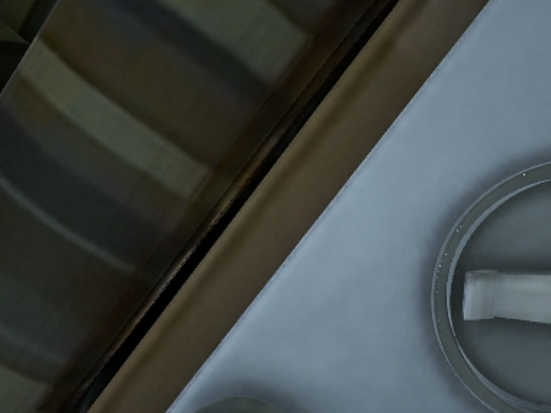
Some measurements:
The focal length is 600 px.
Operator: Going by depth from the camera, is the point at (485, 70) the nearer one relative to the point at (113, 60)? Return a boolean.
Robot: True
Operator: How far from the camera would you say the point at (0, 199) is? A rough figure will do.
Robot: 11 inches
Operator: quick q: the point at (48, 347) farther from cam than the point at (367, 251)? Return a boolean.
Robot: True
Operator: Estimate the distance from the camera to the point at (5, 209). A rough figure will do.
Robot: 11 inches
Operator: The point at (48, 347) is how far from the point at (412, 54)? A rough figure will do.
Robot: 8 inches
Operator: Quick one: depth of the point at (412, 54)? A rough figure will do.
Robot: 10 inches
